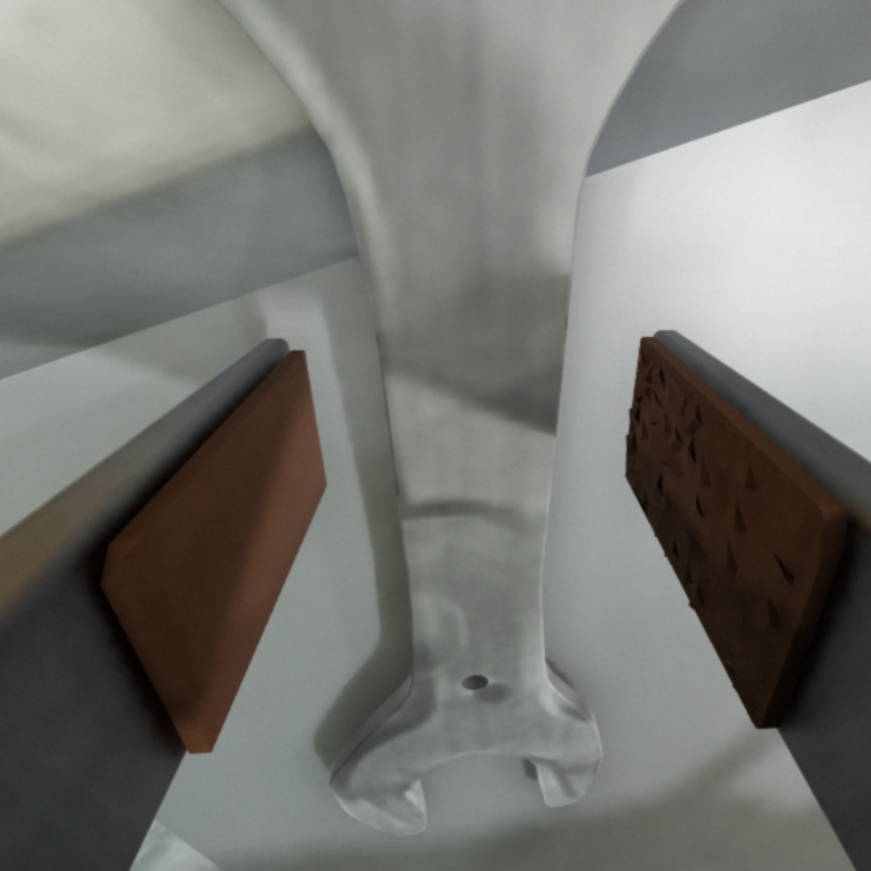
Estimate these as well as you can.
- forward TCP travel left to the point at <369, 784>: 2.6 centimeters.
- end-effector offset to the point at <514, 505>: 0.8 centimeters right / 2.3 centimeters down / 0.7 centimeters forward.
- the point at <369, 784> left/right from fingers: 3.5 centimeters left.
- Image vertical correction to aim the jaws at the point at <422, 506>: Down.
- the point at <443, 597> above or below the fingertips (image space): Below.
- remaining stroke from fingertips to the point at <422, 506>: 0.7 centimeters.
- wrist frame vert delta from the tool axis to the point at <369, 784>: 14.0 centimeters down.
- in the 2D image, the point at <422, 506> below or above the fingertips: Below.
